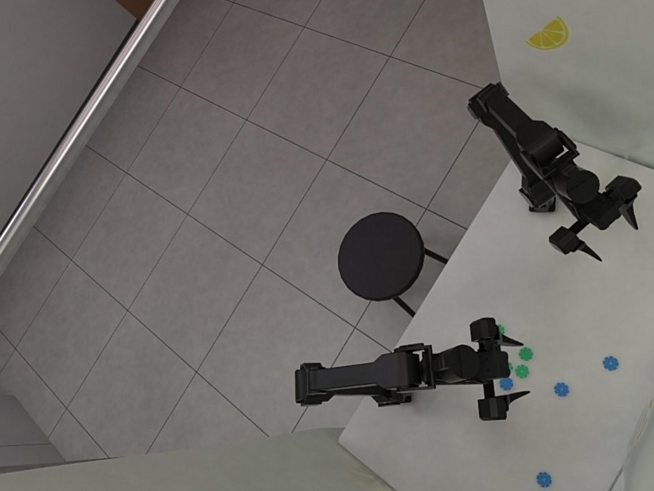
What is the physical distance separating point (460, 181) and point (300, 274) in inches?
33.32

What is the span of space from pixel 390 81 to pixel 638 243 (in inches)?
64.97

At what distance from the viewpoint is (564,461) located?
1169 mm

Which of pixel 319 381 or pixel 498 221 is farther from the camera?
pixel 498 221

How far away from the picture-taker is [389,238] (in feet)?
6.058

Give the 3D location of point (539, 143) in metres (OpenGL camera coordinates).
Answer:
(0.380, 0.183, -0.939)

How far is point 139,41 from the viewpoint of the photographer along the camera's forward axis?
643 millimetres

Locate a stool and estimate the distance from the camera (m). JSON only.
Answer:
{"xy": [383, 266], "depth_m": 1.826}

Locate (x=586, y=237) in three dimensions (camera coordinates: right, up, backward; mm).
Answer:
(640, 20, -1282)

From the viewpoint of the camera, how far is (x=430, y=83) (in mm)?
2495

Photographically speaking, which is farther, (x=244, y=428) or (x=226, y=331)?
(x=226, y=331)

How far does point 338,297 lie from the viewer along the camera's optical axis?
2397 mm

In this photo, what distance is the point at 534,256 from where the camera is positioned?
1328mm

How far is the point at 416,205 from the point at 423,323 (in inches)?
40.03

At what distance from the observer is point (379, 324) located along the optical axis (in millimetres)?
2269

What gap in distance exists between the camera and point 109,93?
2.117 feet

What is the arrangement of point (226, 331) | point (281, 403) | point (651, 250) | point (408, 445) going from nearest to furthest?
1. point (651, 250)
2. point (408, 445)
3. point (281, 403)
4. point (226, 331)

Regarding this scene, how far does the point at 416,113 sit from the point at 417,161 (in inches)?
9.62
